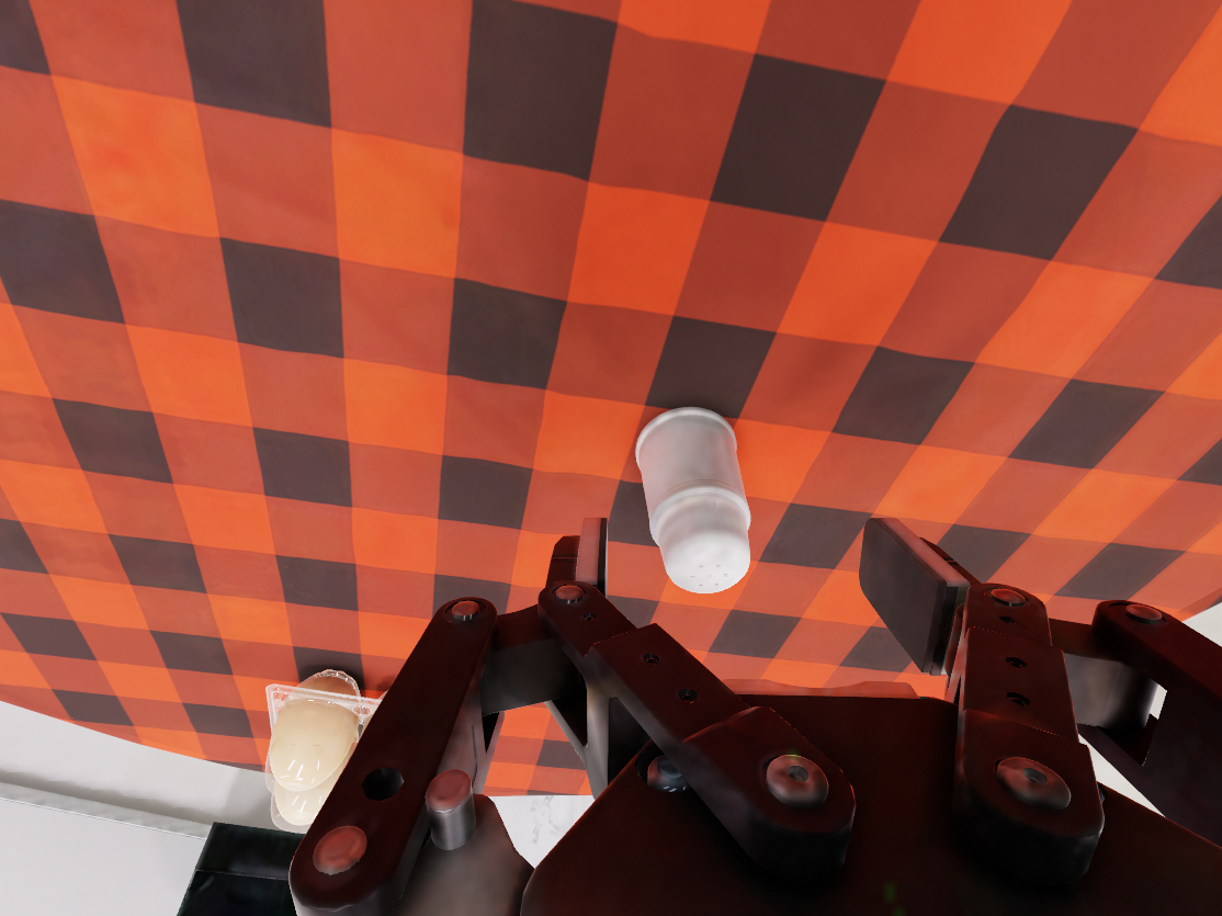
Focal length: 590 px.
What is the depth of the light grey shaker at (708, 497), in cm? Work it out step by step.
Physical size ~ 3.6 cm
Edges: (647, 510), (744, 490)
Apparent size = sqrt((744 - 647)**2 + (510 - 490)**2) = 99 px
Depth = focal length * physical size / apparent size = 590 * 3.6 / 99 = 21.5 cm
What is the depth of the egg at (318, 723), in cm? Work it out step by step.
Physical size ~ 3.6 cm
Edges: (275, 723), (342, 724)
Apparent size = sqrt((342 - 275)**2 + (724 - 723)**2) = 67 px
Depth = focal length * physical size / apparent size = 590 * 3.6 / 67 = 31.7 cm
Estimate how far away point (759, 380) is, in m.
0.234
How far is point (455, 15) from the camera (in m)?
0.164
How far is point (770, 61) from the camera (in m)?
0.170
